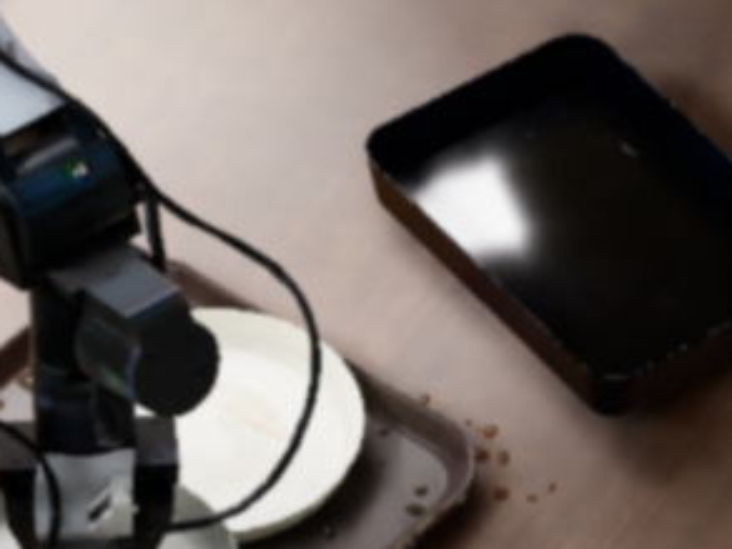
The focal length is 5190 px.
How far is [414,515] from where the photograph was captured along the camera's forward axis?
10.137ft

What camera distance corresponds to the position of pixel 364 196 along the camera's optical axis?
3.29 meters

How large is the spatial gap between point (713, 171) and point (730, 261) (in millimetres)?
64

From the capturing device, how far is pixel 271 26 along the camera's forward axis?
133.79 inches

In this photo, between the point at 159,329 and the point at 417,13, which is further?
the point at 417,13

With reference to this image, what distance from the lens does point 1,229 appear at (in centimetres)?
279.5

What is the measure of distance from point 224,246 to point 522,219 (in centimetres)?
18.8

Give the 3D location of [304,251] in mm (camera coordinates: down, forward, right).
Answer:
(-14, 3251, -38)

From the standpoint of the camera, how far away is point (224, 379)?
3.17m

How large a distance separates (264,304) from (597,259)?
0.21 meters

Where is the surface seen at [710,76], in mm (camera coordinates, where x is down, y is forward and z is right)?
(-128, 3360, 223)

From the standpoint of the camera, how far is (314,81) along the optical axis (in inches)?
132.31

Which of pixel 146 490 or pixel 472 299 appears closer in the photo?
pixel 146 490

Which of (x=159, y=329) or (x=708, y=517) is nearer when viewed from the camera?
(x=159, y=329)

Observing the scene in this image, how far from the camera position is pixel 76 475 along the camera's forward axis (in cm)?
283.8

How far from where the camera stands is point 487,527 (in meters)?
3.09

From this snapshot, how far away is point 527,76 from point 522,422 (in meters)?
0.28
